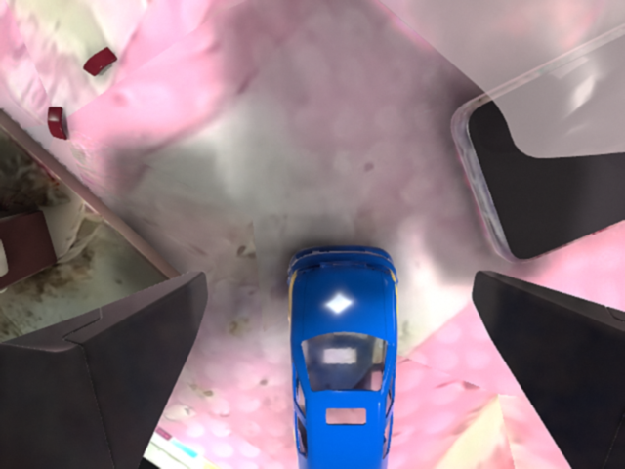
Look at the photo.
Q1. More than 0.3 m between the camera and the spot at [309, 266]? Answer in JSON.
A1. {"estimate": false}

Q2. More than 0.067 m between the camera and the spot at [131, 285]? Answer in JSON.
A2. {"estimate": true}

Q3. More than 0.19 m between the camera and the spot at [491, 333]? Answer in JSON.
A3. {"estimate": false}

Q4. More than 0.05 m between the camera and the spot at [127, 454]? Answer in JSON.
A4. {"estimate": true}

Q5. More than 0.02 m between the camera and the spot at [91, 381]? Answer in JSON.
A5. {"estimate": true}

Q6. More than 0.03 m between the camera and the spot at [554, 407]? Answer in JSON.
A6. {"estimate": true}

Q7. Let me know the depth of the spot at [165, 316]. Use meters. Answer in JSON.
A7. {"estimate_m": 0.082}

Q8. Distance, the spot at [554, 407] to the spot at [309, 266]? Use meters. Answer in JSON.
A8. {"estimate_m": 0.097}

